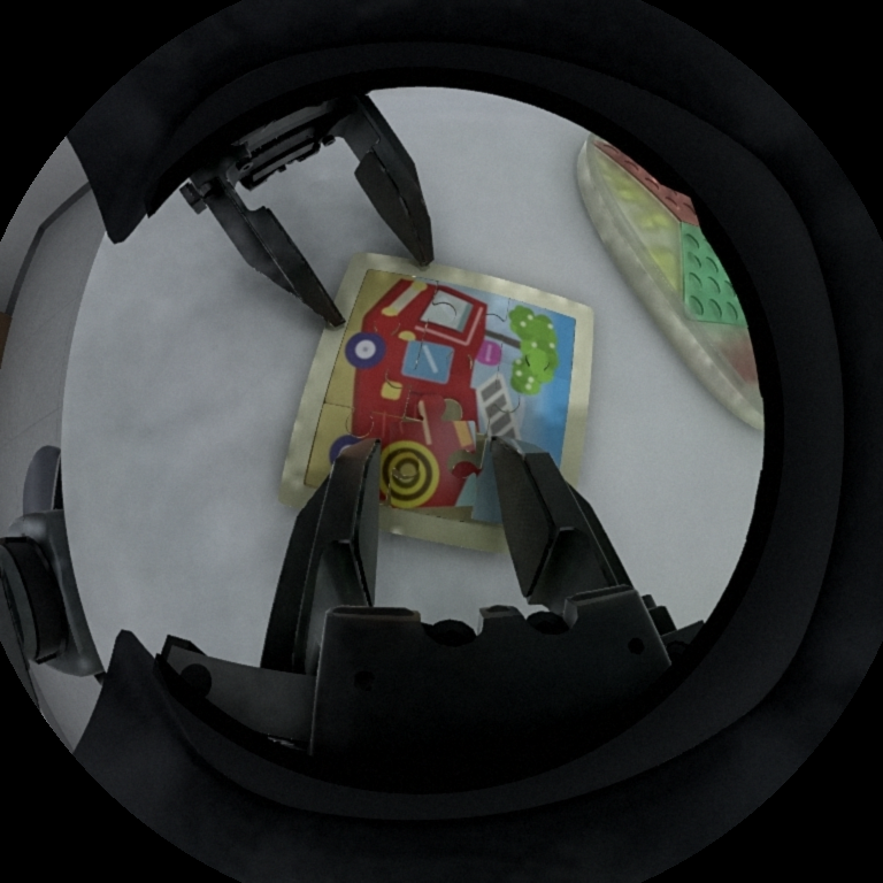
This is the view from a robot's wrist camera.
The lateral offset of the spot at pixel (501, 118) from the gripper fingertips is 5.5 centimetres to the right.
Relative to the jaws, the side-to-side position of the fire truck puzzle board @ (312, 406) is 4.5 centimetres to the left.
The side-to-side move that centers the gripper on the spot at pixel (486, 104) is 4.8 centimetres to the right.
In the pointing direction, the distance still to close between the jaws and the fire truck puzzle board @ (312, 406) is 1.6 centimetres.
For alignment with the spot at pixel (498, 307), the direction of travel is right.
